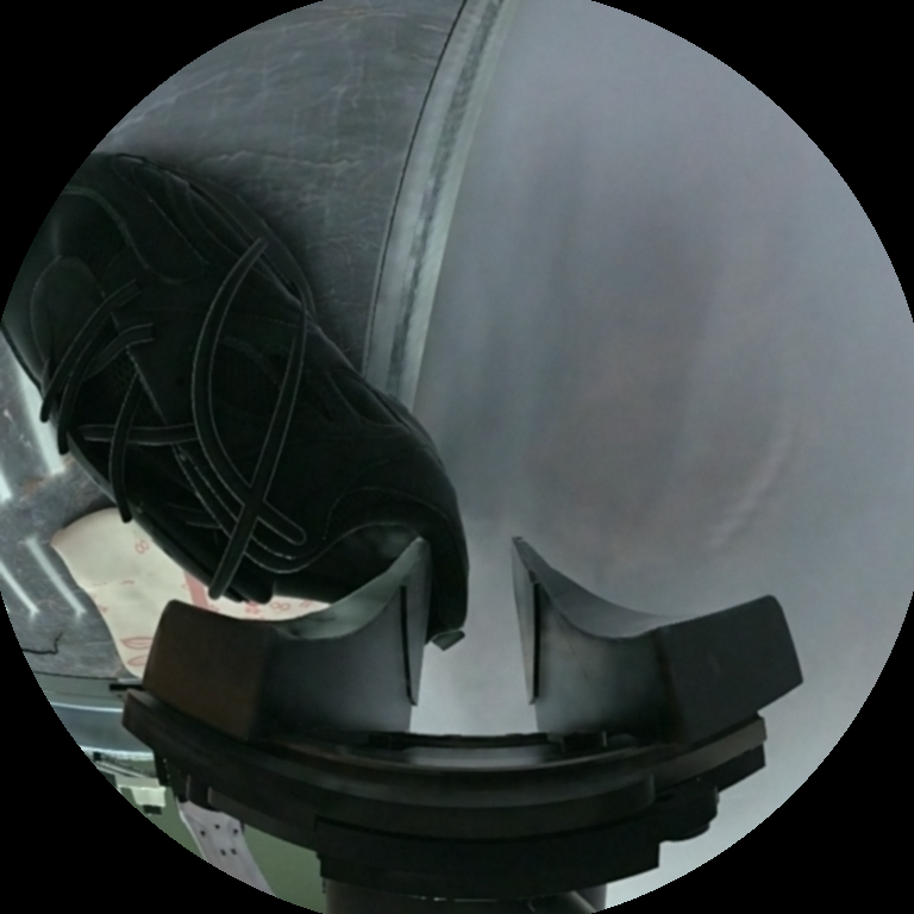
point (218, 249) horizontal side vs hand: Left.
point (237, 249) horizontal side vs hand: Left.
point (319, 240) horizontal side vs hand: Left.
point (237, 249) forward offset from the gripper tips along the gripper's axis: 2 cm.
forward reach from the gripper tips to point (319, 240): 8 cm.
